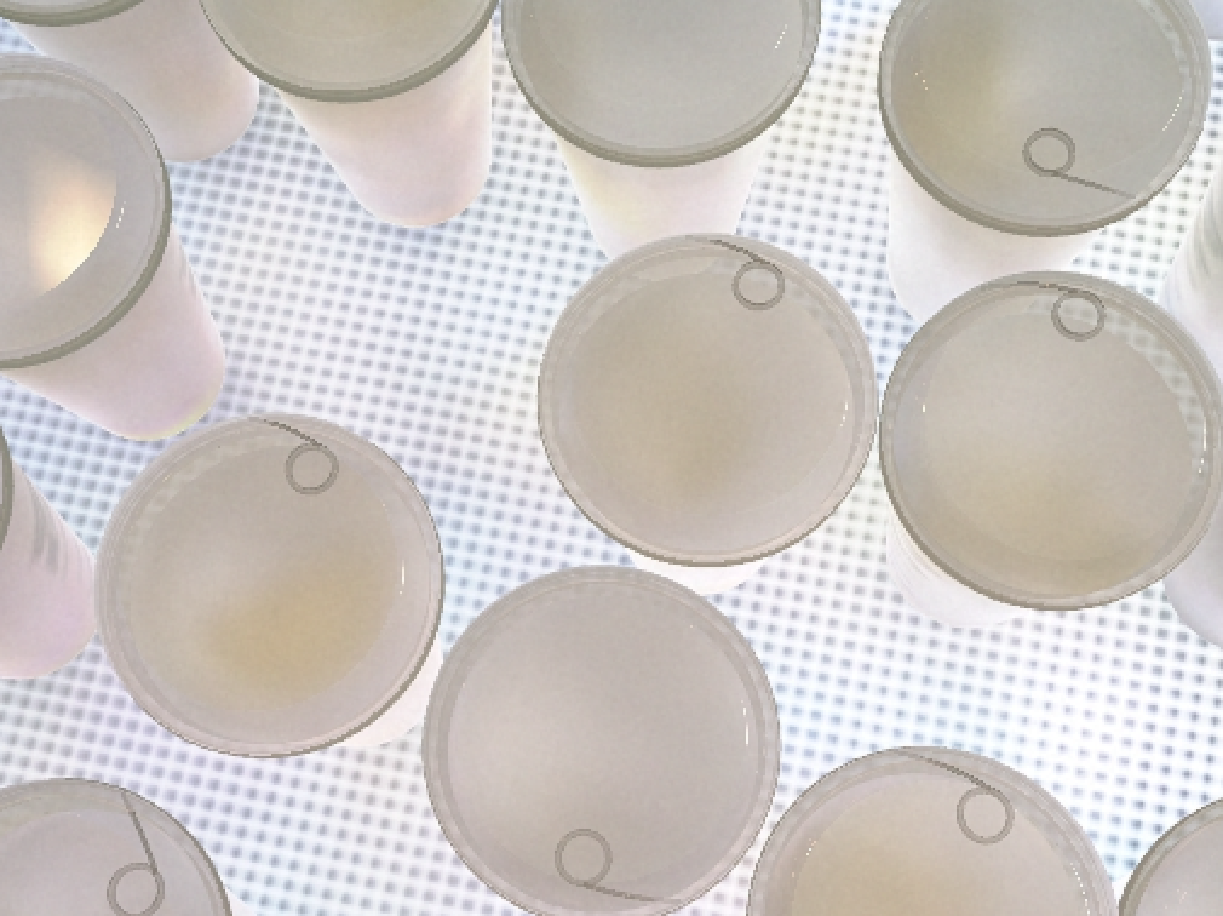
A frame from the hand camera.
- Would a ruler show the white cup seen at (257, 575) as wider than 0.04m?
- Yes.
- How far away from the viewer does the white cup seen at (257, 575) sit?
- 0.43m.
